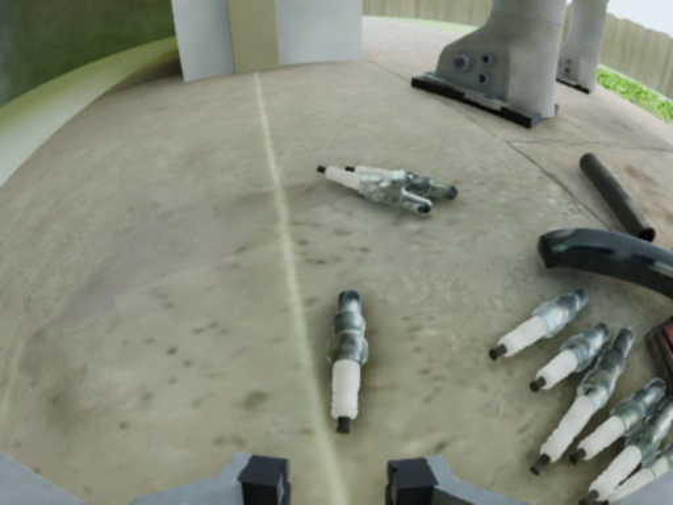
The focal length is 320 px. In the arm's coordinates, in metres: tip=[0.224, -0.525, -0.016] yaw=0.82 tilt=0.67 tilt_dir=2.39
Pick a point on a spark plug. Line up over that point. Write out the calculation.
Spark plug: pixel (348, 320)
Where the gripper would land: (339, 487)
Offset right in the image ≈ 0.003 m
Offset up in the image ≈ 0.069 m
Image right, in the arm's axes = (cos(yaw), sin(yaw)) = (cos(0.82), sin(0.82)) = (0.682, 0.731)
Image up, in the arm's axes = (-sin(yaw), cos(yaw)) = (-0.731, 0.682)
Move = offset right × image right + offset up × image up = 0.003 × (0.682, 0.731) + 0.069 × (-0.731, 0.682) = (-0.048, 0.049) m
Target = tip + move = (0.224, -0.525) + (-0.048, 0.049) = (0.176, -0.476) m
Length of the move = √((-0.048)² + 0.049²) = 0.069 m
Lined up before moving (within 0.02 m)? 0.069 ≥ 0.02, so no
